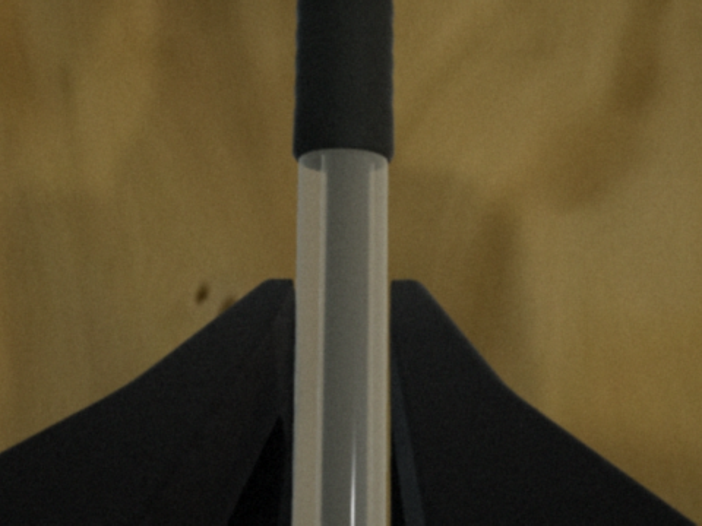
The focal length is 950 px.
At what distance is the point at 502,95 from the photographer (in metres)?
0.18

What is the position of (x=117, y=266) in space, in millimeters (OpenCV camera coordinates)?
(-52, 1, 213)

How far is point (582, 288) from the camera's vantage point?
0.547ft

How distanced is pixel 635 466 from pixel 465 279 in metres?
0.04

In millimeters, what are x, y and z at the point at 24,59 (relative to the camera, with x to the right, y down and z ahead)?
(-81, -50, 238)

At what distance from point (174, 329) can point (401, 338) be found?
13.5 centimetres

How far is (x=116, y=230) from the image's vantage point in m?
0.21

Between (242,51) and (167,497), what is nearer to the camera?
(167,497)

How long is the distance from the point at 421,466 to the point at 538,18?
145 millimetres

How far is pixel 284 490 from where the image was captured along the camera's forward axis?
8.9 centimetres

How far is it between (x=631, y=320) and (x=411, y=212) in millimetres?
47

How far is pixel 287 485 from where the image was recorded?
0.298ft

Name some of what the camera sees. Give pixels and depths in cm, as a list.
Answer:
- clear pen (337,189): 9.6 cm

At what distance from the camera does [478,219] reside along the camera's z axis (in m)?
0.18

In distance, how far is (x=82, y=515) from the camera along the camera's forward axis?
46 mm

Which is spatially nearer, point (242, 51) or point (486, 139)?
point (486, 139)

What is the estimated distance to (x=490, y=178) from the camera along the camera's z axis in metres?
0.18

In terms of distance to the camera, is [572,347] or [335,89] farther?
[572,347]
